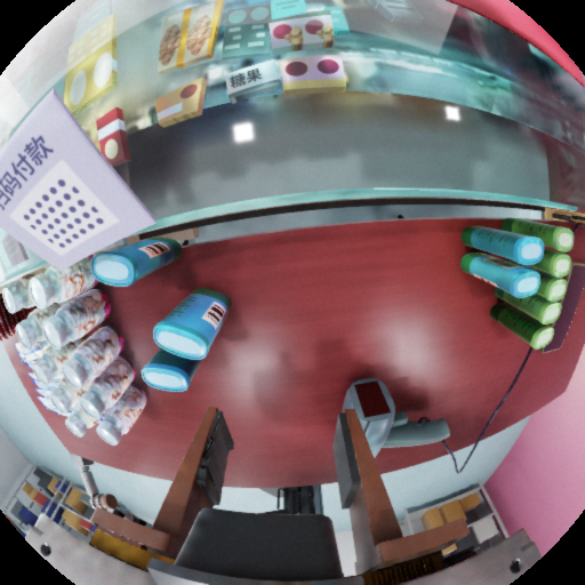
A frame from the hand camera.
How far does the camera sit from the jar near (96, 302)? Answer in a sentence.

The jar near (96, 302) sits about 20cm away.

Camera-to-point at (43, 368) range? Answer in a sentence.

The depth is 16cm.

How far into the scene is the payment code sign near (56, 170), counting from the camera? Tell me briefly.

Somewhere near 6cm.

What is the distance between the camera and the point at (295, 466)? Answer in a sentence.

That's 31cm.

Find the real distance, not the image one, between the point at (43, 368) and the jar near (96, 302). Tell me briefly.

~10cm

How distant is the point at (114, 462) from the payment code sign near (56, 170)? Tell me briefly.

Roughly 55cm in a straight line.

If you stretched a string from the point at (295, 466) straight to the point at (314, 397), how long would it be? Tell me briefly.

Estimated: 15cm.

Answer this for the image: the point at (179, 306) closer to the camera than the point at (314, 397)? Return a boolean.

true

